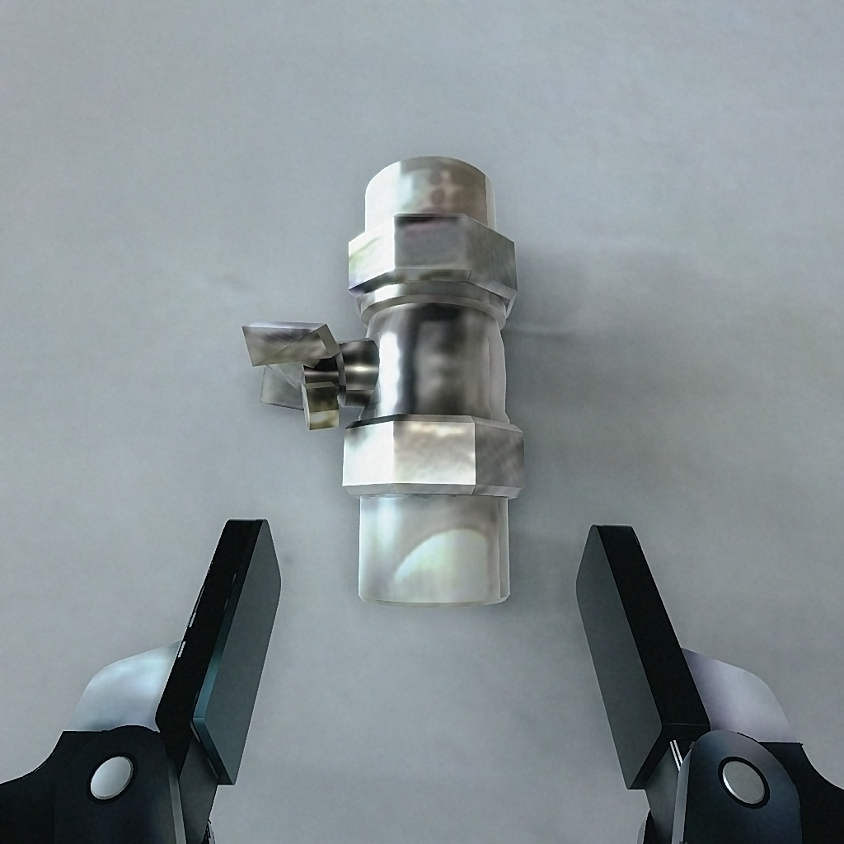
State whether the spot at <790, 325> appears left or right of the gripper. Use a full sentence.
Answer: For alignment with the spot at <790, 325>, the direction of travel is right.
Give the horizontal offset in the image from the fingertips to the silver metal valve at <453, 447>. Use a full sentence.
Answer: Seen from the wrist camera, the silver metal valve is offset from the fingertips by 0.5 cm right.
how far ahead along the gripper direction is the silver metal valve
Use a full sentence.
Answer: Moving straight along its axis, the tool tip reaches the level of the silver metal valve after 0.7 cm.
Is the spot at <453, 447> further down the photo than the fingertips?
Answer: No.
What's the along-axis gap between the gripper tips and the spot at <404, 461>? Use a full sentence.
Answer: Along where the gripper points, the separation between its tips and the spot at <404, 461> is 0.5 cm.
